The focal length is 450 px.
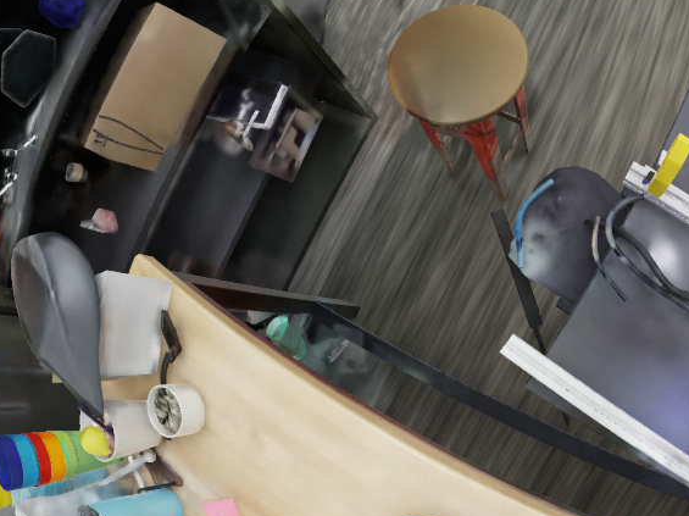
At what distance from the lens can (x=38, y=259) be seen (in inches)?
24.72

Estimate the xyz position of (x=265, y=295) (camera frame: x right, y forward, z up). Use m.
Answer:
(-0.198, 1.106, -0.094)

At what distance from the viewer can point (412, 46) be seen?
3.232 ft

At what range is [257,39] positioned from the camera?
1.431 m

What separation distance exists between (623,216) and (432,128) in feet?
2.400

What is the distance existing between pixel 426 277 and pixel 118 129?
111.4 cm

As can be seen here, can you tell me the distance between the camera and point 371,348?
1.264 meters

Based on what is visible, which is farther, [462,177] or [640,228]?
[462,177]

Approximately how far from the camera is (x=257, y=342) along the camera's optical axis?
26.56 inches

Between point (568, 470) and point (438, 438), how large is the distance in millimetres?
475

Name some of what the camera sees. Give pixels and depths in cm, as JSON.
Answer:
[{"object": "stool", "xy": [459, 71], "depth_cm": 92.6}]

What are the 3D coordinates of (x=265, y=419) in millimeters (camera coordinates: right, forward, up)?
(-121, 625, -234)

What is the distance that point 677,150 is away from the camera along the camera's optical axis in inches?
13.81

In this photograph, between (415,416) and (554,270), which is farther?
(415,416)

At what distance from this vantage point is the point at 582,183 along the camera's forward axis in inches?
20.99

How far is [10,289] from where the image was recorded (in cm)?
84.0

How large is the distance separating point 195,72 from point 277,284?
37.09 inches
